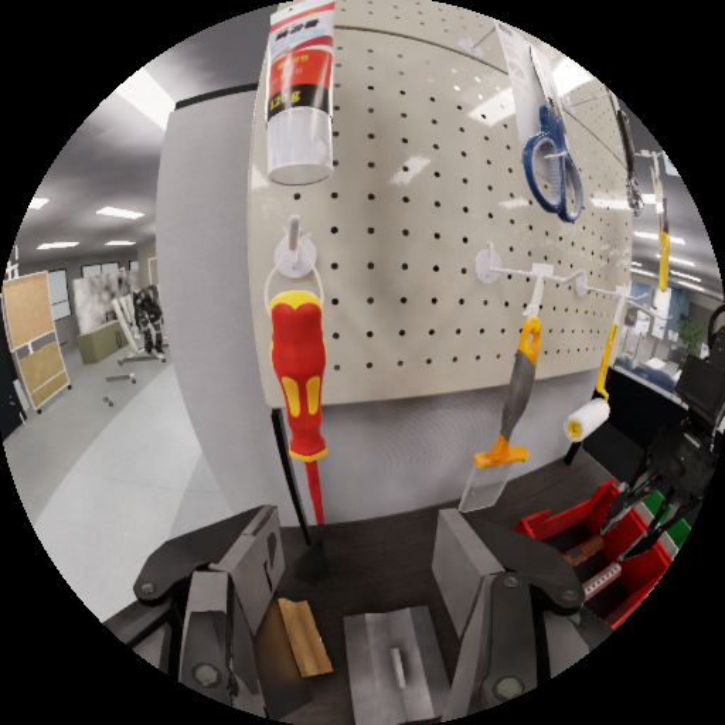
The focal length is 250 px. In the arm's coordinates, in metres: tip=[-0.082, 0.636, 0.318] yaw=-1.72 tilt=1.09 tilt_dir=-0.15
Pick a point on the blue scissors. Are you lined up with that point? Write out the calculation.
Blue scissors: at (550, 153)
Spot straight below the gripper: (359, 632)
Offset right in the image: about 0.132 m
Offset up in the image: about 0.103 m
Image right, in the arm's axes = (cos(yaw), sin(yaw)) = (cos(-1.72), sin(-1.72)) = (-0.149, -0.989)
Image up, in the arm's axes = (-sin(yaw), cos(yaw)) = (0.989, -0.149)
Move = offset right * image right + offset up * image up = 0.132 * (-0.149, -0.989) + 0.103 * (0.989, -0.149) = (0.082, -0.146) m
Goal = tip + move = (-0.082, 0.636) + (0.082, -0.146) = (0.000, 0.490) m
Distance to move = sqrt(0.082^2 + (-0.146)^2) = 0.167 m
Lined up (within 0.02 m)? 0.167 >= 0.02, so no
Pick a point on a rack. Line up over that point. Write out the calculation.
Rack: at (300, 618)
Spot straight below the gripper: (359, 632)
Offset right in the image: about -0.075 m
Offset up in the image: about 0.016 m
Image right, in the arm's axes = (cos(yaw), sin(yaw)) = (cos(-1.72), sin(-1.72)) = (-0.149, -0.989)
Image up, in the arm's axes = (-sin(yaw), cos(yaw)) = (0.989, -0.149)
Move = offset right * image right + offset up * image up = -0.075 * (-0.149, -0.989) + 0.016 * (0.989, -0.149) = (0.027, 0.072) m
Goal = tip + move = (-0.082, 0.636) + (0.027, 0.072) = (-0.055, 0.708) m
Distance to move = sqrt(0.027^2 + 0.072^2) = 0.077 m
Lined up before moving (within 0.02 m)? 0.077 >= 0.02, so no
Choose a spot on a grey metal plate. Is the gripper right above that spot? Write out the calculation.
Grey metal plate: at (398, 633)
Spot straight below the gripper: (359, 632)
Offset right in the image: about 0.048 m
Offset up in the image: about -0.003 m
Image right, in the arm's axes = (cos(yaw), sin(yaw)) = (cos(-1.72), sin(-1.72)) = (-0.149, -0.989)
Image up, in the arm's axes = (-sin(yaw), cos(yaw)) = (0.989, -0.149)
Move = offset right * image right + offset up * image up = 0.048 * (-0.149, -0.989) + (-0.003) * (0.989, -0.149) = (-0.010, -0.047) m
Goal = tip + move = (-0.082, 0.636) + (-0.010, -0.047) = (-0.092, 0.589) m
Distance to move = sqrt((-0.010)^2 + (-0.047)^2) = 0.048 m
Lined up (within 0.02 m)? 0.048 >= 0.02, so no
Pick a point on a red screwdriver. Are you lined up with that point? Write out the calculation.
Red screwdriver: at (293, 358)
Spot straight below the gripper: (359, 632)
Offset right in the image: about -0.032 m
Offset up in the image: about 0.062 m
Image right, in the arm's axes = (cos(yaw), sin(yaw)) = (cos(-1.72), sin(-1.72)) = (-0.149, -0.989)
Image up, in the arm's axes = (-sin(yaw), cos(yaw)) = (0.989, -0.149)
Move = offset right * image right + offset up * image up = -0.032 * (-0.149, -0.989) + 0.062 * (0.989, -0.149) = (0.066, 0.022) m
Goal = tip + move = (-0.082, 0.636) + (0.066, 0.022) = (-0.016, 0.658) m
Distance to move = sqrt(0.066^2 + 0.022^2) = 0.070 m
Lined up (within 0.02 m)? 0.070 >= 0.02, so no
